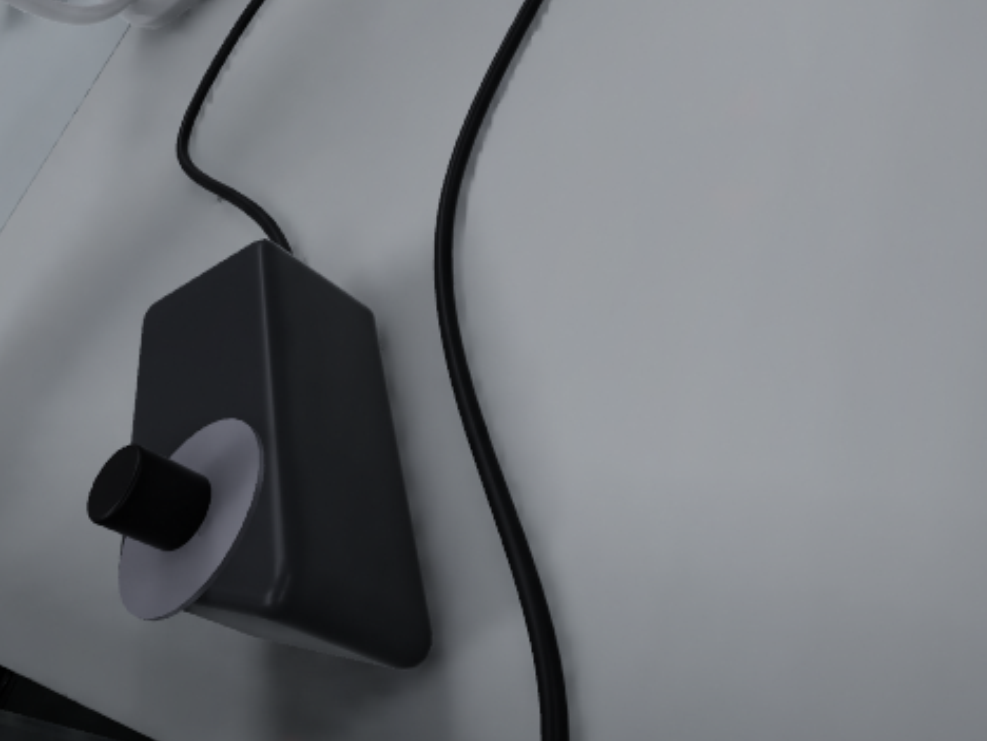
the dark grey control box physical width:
5.0 centimetres
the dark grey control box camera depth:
17.4 centimetres
